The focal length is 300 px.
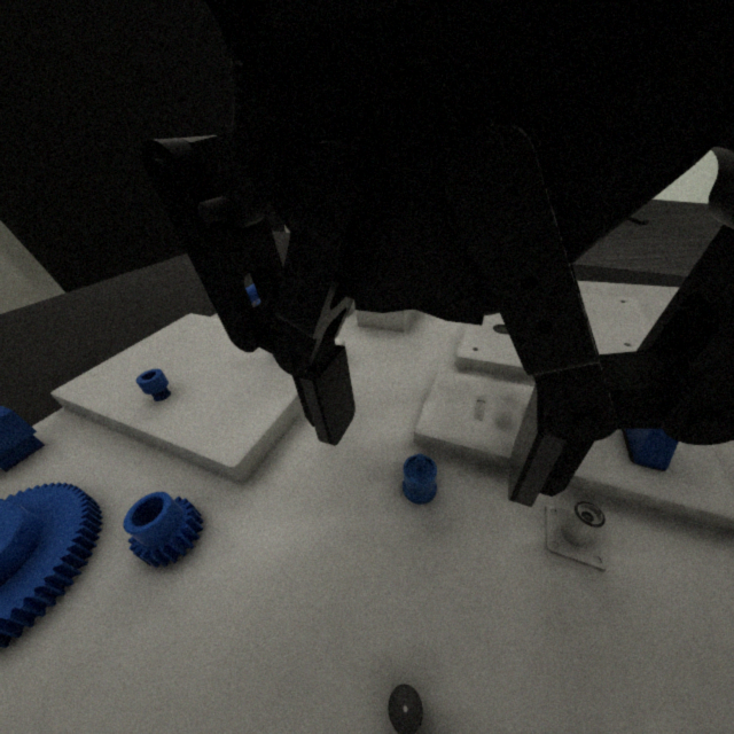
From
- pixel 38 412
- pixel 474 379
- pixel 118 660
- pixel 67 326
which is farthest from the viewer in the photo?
pixel 67 326

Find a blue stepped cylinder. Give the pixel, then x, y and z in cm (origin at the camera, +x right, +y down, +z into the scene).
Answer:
(414, 467), at (1.9, 4.0, 12.1)

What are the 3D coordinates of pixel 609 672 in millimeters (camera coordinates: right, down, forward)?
(66, 83, 81)

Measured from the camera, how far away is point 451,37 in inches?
1.64

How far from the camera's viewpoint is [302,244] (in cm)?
6.4

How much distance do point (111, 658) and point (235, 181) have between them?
0.145 meters

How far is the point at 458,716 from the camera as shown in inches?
3.06

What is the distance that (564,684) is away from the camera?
80 millimetres

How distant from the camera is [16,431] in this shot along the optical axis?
15.4 centimetres

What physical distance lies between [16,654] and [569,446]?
181mm

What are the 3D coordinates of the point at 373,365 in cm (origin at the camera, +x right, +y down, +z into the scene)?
(0.4, -0.1, 19.9)

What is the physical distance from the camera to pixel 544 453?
80 mm

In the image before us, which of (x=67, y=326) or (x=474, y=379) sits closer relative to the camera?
(x=474, y=379)

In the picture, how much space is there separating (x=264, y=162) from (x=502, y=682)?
143 mm

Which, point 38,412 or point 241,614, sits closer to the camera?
point 241,614

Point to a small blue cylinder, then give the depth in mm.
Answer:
(157, 383), 161 mm

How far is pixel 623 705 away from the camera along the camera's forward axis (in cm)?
7.7

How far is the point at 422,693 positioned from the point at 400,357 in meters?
0.155

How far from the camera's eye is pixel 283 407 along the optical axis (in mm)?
154

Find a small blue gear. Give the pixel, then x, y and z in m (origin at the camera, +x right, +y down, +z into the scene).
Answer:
(168, 536), at (-0.073, 0.062, 0.110)
